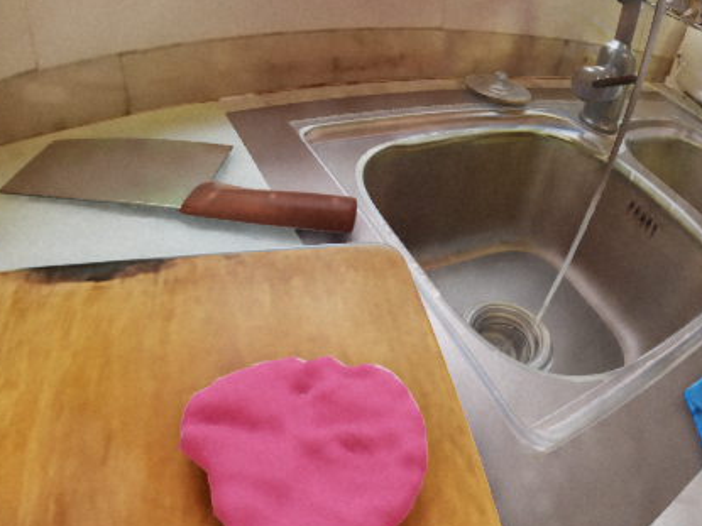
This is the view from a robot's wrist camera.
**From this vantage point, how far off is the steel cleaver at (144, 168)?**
33.6 cm

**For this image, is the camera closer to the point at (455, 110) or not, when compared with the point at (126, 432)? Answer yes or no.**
no

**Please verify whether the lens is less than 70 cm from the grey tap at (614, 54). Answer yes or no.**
yes

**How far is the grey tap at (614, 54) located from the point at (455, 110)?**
20.8 cm

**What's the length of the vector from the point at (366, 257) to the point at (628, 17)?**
44.8 cm

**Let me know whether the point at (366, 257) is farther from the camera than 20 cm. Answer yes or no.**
yes

